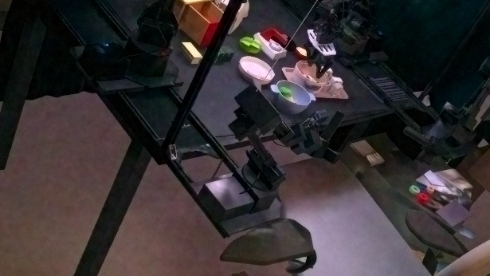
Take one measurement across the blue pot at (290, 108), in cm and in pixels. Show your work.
True size ≈ 12.5 cm
Edges: (272, 84), (305, 108)
Size in the image = √((305 - 272)² + (108 - 84)²) = 41 px
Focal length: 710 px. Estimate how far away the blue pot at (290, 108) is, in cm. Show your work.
Depth = focal length · true size / size in the image = 710 · 12.5 / 41 = 216.5 cm
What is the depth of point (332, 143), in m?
3.022
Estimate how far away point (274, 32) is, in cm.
240.4
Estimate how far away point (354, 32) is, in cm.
258.2
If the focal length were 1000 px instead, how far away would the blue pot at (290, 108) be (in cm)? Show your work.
Depth = focal length · true size / size in the image = 1000 · 12.5 / 41 = 304.9 cm
